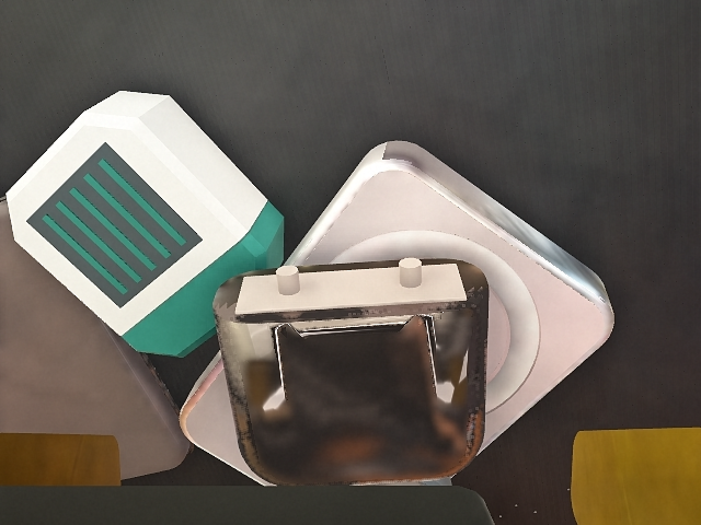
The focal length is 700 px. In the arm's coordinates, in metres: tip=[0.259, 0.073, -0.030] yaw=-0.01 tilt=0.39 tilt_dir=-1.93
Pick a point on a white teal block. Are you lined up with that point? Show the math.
White teal block: at (128, 196)
Spot straight below the gripper: (362, 409)
Offset right in the image: about -0.051 m
Offset up in the image: about 0.034 m
Image right, in the arm's axes = (cos(yaw), sin(yaw)) = (cos(-0.01), sin(-0.01)) = (1.000, -0.010)
Image up, in the arm's axes = (-sin(yaw), cos(yaw)) = (0.010, 1.000)
Move = offset right * image right + offset up * image up = -0.051 * (1.000, -0.010) + 0.034 * (0.010, 1.000) = (-0.051, 0.035) m
Goal = tip + move = (0.259, 0.073) + (-0.051, 0.035) = (0.208, 0.108) m
Length of the move = sqrt((-0.051)^2 + 0.035^2) = 0.062 m
Lined up (within 0.02 m)? 0.062 >= 0.02, so no
